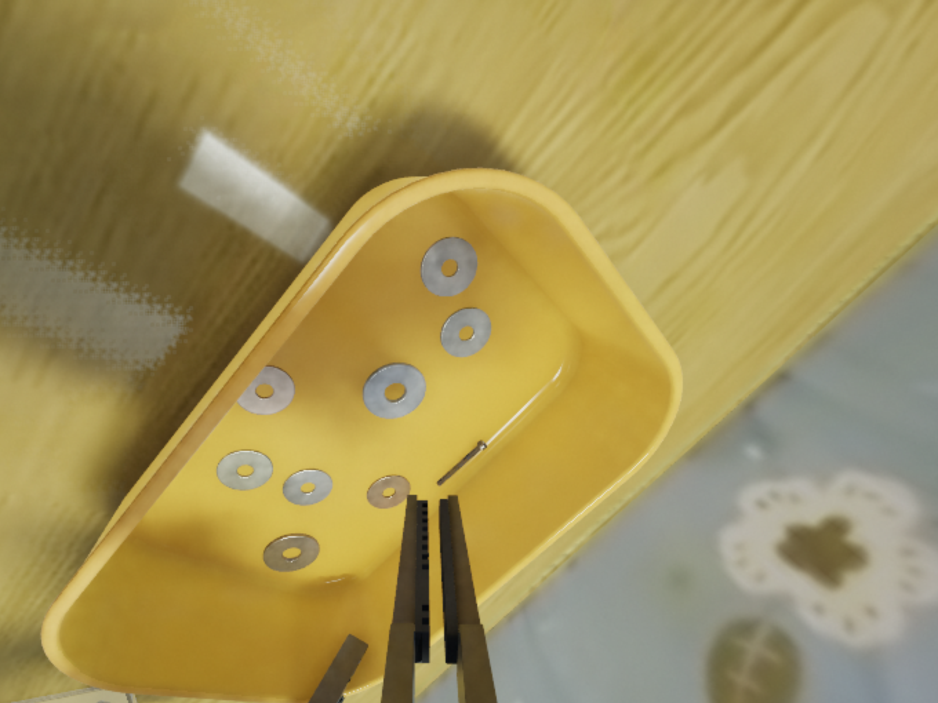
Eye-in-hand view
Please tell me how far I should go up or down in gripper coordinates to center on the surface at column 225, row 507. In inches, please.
1.4 inches down
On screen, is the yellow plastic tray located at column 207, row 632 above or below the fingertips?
Below
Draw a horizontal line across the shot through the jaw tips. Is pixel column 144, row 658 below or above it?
Below
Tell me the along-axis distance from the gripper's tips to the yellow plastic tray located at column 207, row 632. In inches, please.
0.6 inches
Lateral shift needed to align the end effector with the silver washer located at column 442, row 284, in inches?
0.2 inches to the right
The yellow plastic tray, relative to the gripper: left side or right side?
Left
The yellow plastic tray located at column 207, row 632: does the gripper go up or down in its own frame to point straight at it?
Down
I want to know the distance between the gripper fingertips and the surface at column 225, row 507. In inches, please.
4.6 inches
